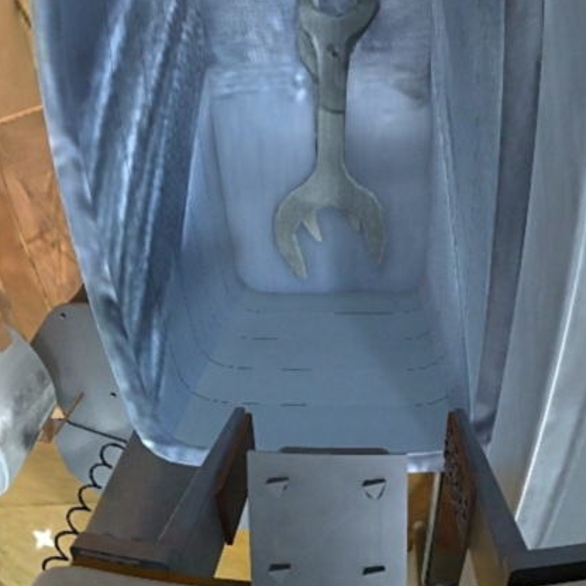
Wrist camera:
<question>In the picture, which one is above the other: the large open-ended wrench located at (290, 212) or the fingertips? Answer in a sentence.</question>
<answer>In the picture, the large open-ended wrench located at (290, 212) is above the fingertips.</answer>
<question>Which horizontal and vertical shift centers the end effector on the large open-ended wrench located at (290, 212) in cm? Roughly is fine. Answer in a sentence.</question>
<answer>Slide 8 centimetres left and 3 centimetres up.</answer>
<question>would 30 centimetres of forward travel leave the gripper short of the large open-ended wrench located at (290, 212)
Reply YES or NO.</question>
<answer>YES</answer>
